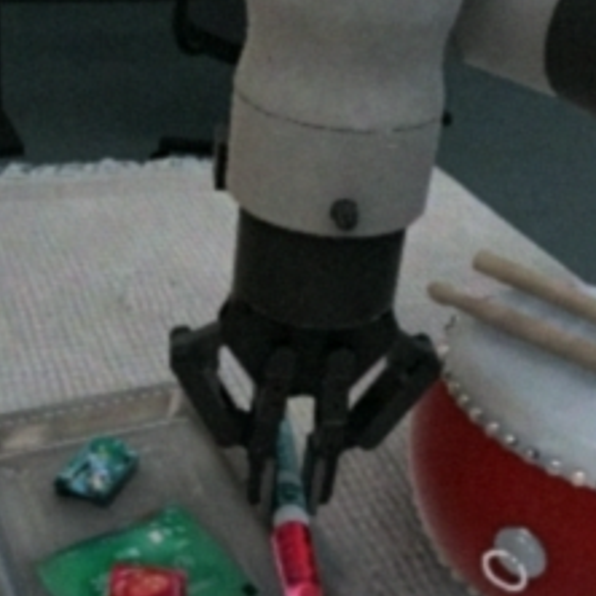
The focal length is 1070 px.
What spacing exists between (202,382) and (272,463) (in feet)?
0.195

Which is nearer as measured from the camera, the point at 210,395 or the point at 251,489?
the point at 210,395

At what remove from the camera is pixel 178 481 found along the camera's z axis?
69.6cm

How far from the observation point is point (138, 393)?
0.743 meters

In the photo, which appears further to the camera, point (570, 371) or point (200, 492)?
point (200, 492)

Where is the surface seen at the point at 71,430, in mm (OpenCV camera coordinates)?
(-151, 88, 720)

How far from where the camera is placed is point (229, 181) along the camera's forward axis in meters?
0.452

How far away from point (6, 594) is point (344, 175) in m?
0.309

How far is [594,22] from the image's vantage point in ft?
1.272

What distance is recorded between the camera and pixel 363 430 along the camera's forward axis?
522 millimetres

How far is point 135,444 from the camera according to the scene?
0.724 meters

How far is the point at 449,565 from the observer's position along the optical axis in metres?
0.635

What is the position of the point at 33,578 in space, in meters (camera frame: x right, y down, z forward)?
(-0.148, 0.157, 0.612)

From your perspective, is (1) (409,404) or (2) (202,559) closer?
(1) (409,404)

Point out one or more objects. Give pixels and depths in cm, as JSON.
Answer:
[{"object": "wooden drumstick", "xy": [444, 296], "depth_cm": 64.9}, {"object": "green packet", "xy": [194, 549], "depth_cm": 63.4}]

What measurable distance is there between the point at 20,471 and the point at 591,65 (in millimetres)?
454

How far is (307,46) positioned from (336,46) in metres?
0.012

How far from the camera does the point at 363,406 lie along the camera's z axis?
1.767 feet
